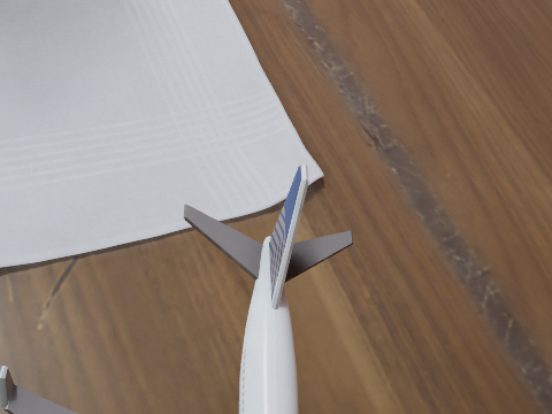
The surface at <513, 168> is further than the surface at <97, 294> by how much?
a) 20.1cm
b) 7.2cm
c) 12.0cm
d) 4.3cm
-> c
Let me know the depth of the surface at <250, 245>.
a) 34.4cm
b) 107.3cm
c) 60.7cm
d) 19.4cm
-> d
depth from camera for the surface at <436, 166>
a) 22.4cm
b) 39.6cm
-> b
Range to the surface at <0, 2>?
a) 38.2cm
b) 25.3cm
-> a
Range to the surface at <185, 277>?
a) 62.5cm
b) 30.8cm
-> b
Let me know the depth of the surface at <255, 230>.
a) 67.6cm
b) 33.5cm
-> b
